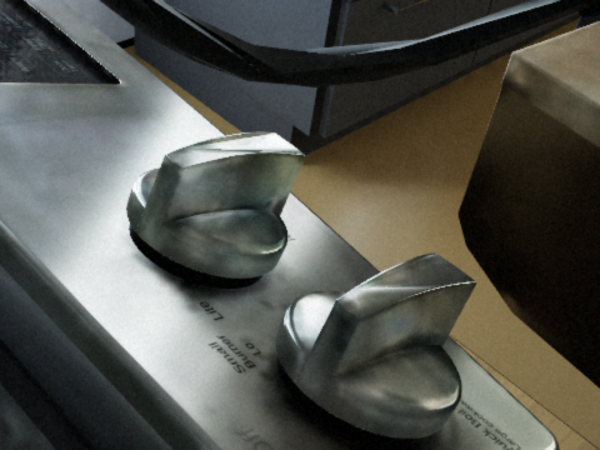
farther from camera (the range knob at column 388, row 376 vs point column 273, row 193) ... Point column 273, row 193
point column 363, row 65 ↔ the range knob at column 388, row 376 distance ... 4.5 inches
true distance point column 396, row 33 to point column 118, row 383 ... 60.9 inches
